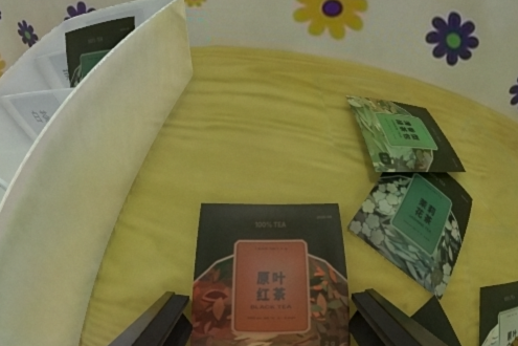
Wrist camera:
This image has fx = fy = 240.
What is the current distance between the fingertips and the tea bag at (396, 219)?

0.088 meters.

